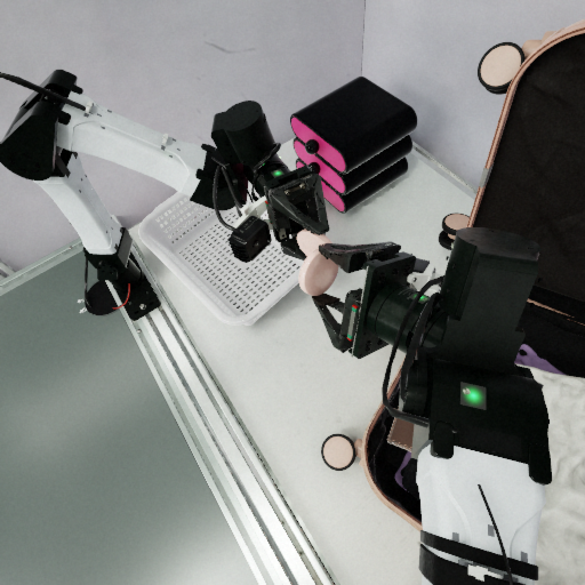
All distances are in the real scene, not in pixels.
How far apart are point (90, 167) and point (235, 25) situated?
43.3cm

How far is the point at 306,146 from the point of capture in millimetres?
798

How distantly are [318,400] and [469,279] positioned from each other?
490mm

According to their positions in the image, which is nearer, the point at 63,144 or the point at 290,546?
the point at 63,144

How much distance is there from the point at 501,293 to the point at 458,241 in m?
0.05

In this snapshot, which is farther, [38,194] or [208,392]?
[38,194]

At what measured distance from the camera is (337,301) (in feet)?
1.48

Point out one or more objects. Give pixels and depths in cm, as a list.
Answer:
- white plastic basket (168, 258): 77.0 cm
- pink round cosmetic compact (313, 270): 42.9 cm

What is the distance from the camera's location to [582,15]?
572 millimetres

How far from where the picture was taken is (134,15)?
0.69 m

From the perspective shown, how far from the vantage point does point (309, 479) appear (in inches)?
25.28

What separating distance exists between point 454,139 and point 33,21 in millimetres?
859

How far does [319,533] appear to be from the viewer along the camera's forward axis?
603 mm

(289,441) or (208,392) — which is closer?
(289,441)

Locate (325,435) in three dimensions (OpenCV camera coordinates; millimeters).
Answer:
(57, 253, 673)

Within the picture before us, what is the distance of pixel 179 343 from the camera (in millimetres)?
775

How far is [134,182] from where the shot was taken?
3.049 ft

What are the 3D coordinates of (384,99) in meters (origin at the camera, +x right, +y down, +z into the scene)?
(0.195, -0.408, 0.809)
